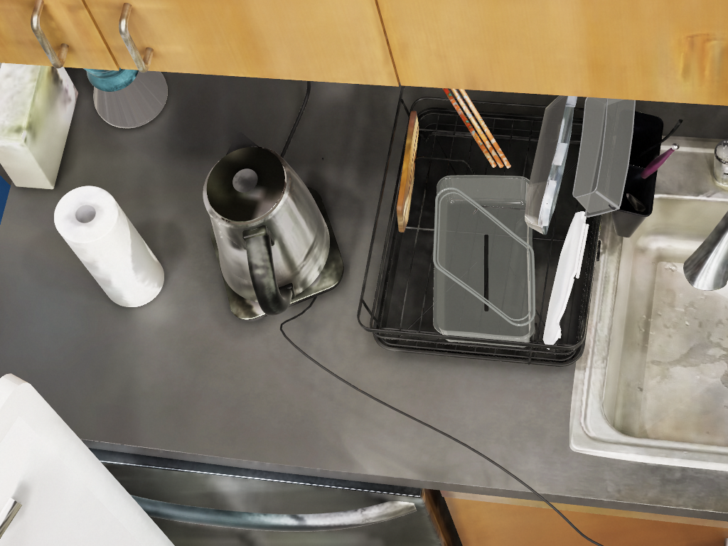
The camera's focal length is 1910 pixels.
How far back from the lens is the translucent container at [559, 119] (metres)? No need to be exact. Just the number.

2.6

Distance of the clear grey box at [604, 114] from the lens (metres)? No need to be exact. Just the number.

2.6

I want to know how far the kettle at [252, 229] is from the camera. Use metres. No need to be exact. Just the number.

2.5

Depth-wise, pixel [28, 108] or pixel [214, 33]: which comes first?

pixel [214, 33]

